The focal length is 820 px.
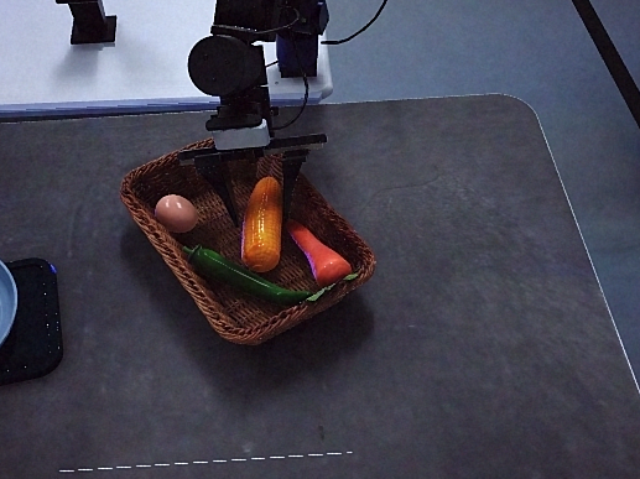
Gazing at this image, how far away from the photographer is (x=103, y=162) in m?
1.088

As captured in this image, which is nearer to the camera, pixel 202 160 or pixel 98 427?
pixel 98 427

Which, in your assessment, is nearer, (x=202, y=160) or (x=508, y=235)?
(x=202, y=160)

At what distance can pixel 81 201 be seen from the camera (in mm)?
1043

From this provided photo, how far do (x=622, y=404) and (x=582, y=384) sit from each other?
4.4 centimetres

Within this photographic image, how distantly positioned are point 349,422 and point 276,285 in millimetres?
184

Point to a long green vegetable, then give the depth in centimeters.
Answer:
(243,284), 91.9 centimeters

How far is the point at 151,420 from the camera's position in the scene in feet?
2.782

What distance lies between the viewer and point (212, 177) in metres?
0.940

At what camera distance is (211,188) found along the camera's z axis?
1.042m

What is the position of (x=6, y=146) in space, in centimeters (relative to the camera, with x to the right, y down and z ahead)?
(-42.2, -12.5, 110.4)

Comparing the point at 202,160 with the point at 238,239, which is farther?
the point at 238,239

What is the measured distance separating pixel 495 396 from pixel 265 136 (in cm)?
36.7

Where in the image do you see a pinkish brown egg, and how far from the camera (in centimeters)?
(185,215), 96.2 centimeters

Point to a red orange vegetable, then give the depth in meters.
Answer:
(322, 261), 0.900 meters

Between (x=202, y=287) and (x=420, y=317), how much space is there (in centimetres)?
24.8

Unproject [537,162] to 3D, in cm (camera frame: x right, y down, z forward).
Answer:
(28.9, -10.2, 110.2)

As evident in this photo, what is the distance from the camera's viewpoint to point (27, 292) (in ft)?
3.094

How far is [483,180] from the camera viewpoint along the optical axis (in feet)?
3.541

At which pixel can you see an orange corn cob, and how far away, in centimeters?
(256, 220), 94.6 centimeters

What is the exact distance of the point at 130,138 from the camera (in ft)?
3.672
